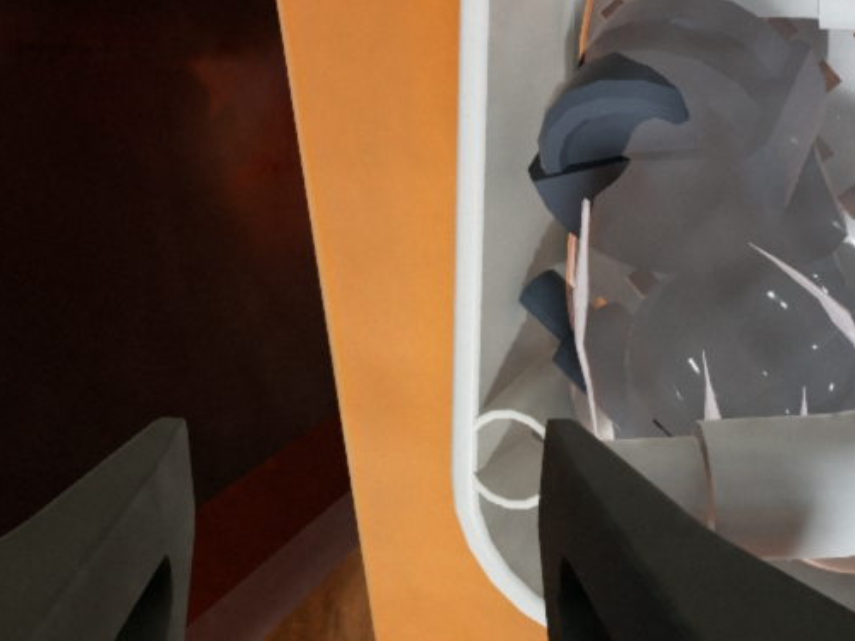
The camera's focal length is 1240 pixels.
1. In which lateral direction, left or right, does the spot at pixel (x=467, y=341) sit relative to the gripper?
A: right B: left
A
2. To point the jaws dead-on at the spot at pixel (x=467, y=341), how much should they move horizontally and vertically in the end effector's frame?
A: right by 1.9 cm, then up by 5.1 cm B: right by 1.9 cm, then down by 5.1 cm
B
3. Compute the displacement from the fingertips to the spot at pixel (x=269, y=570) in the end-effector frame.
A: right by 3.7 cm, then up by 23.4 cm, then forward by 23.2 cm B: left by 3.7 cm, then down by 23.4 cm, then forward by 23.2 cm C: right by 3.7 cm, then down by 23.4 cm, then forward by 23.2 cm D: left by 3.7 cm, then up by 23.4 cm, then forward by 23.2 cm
B
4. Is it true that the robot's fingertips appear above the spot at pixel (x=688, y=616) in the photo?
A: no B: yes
B
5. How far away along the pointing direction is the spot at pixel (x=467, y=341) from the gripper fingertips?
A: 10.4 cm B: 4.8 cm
A
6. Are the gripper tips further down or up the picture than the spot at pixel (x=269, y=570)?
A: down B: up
B
